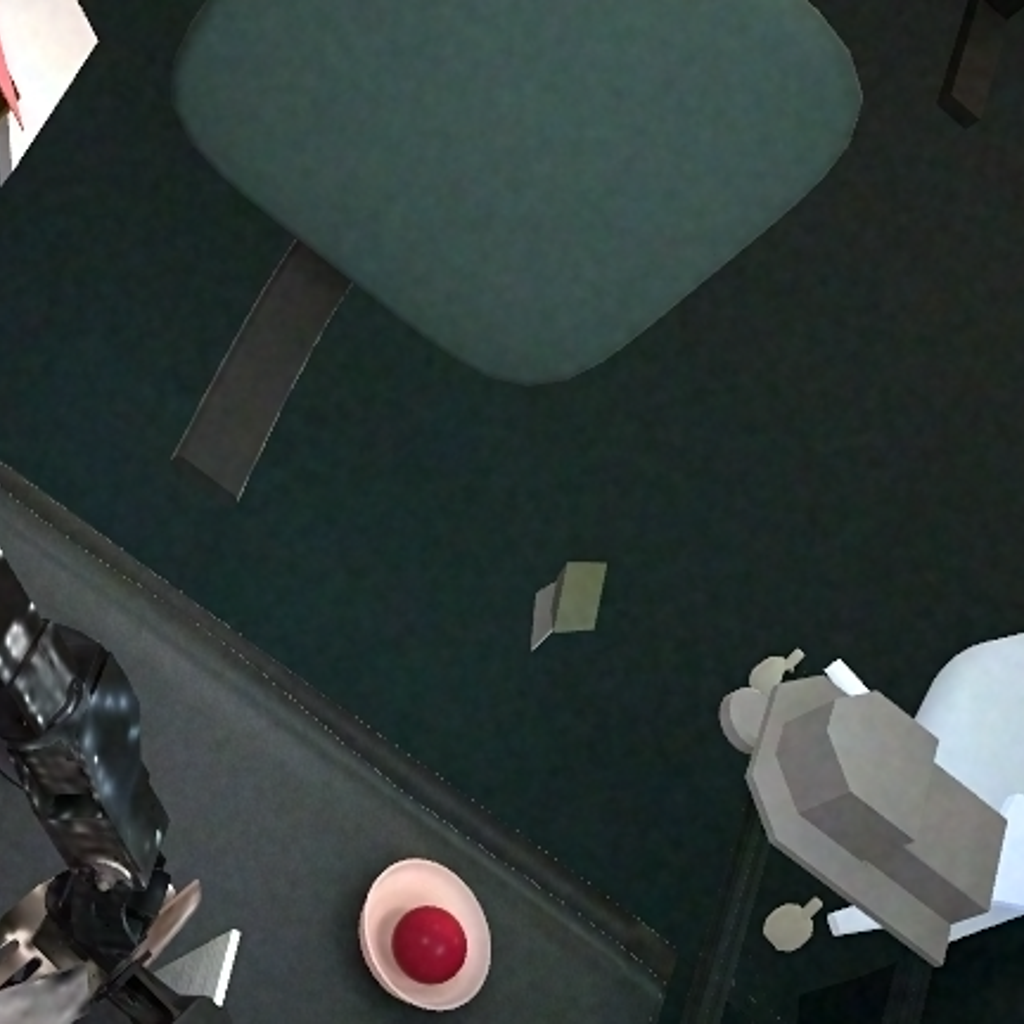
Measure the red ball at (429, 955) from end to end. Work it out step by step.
True size ~ 5.2 cm
Edge pixels: (429, 905), (429, 985)
Apparent size = 985 - 905 = 80 px
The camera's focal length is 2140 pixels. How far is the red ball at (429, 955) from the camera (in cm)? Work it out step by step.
Depth = focal length * true size / apparent size = 2140 * 5.2 / 80 = 139.1 cm
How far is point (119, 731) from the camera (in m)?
1.04
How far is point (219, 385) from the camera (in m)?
1.96
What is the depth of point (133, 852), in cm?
104.5
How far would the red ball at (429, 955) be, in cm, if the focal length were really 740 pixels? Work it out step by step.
Depth = focal length * true size / apparent size = 740 * 5.2 / 80 = 48.1 cm
